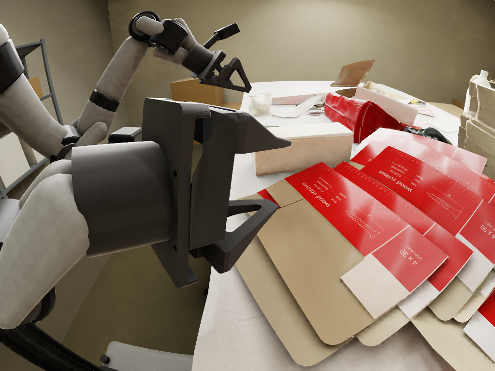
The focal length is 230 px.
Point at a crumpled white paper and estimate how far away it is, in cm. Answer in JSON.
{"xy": [290, 111], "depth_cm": 92.7}
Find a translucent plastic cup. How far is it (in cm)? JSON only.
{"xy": [259, 96], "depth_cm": 86.4}
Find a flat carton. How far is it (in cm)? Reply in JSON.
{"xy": [337, 283], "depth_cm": 24.0}
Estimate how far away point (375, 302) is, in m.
0.203
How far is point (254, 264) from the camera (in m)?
0.301
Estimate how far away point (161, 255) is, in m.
0.138
